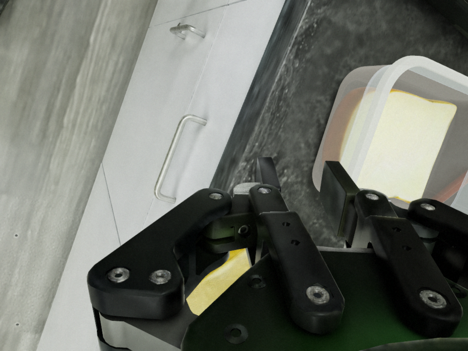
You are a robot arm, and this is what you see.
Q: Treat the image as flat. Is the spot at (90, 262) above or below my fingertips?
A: Below
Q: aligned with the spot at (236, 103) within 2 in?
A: Yep
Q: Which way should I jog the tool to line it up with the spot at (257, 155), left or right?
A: Left
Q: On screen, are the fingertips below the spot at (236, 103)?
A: Yep
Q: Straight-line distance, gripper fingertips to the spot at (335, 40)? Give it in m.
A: 0.161 m
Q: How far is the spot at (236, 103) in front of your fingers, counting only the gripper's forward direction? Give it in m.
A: 0.180 m
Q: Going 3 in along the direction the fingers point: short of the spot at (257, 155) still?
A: Yep
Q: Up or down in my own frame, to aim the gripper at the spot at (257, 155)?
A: Down
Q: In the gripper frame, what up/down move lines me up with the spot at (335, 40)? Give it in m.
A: 0.058 m up
